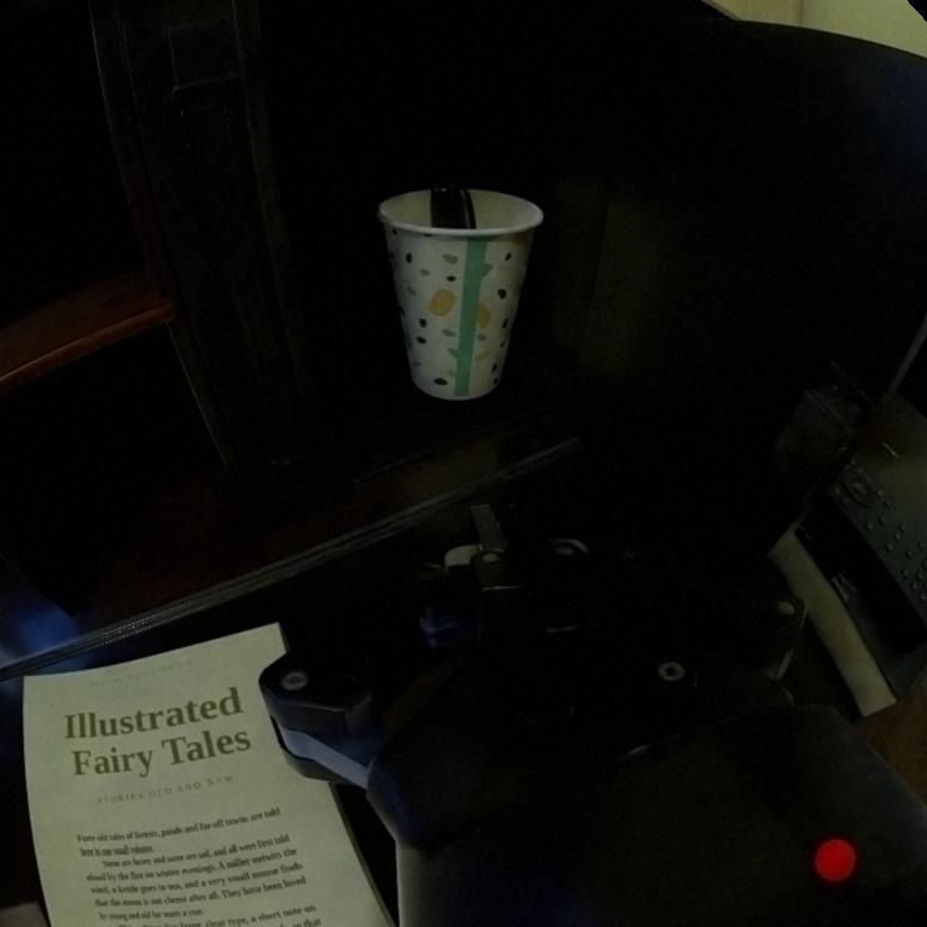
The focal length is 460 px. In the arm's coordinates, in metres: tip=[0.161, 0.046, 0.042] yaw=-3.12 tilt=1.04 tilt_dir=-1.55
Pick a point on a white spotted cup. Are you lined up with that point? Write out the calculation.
White spotted cup: pixel (438, 273)
Going straight down, the gripper lands at: (485, 587)
Error right in the picture ≈ -0.010 m
Error up in the picture ≈ 0.113 m
Picture right, in the arm's axes = (cos(yaw), sin(yaw)) = (cos(-3.12), sin(-3.12)) = (-1.000, -0.022)
Picture up, in the arm's axes = (-sin(yaw), cos(yaw)) = (0.022, -1.000)
Move = error right × picture right + error up × picture up = -0.010 × (-1.000, -0.022) + 0.113 × (0.022, -1.000) = (0.012, -0.113) m
Target = tip + move = (0.161, 0.046) + (0.012, -0.113) = (0.173, -0.067) m
Length of the move = √(0.012² + (-0.113)²) = 0.114 m
Lined up (within 0.02 m)? 0.114 ≥ 0.02, so no
